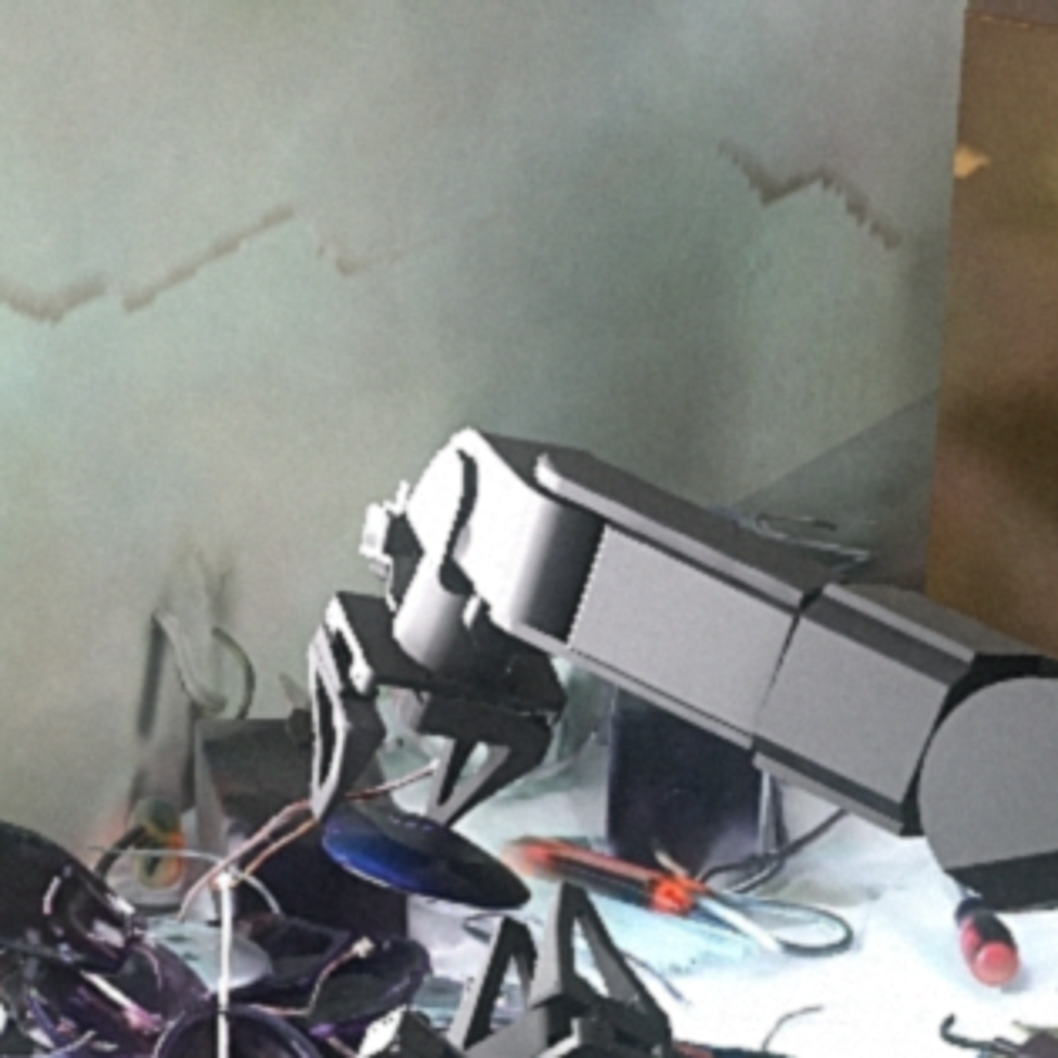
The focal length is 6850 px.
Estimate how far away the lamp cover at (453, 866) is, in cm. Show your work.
Real size ≈ 9.9 cm
Endpoints: (326, 824), (530, 892)
Apparent size = √((530 − 326)² + (892 − 824)²) = 215 px
Depth = focal length × real size ÷ apparent size = 6850 × 9.9 ÷ 215 = 315.4 cm
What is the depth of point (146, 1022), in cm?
317.7
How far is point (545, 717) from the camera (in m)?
3.130
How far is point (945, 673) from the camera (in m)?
2.900
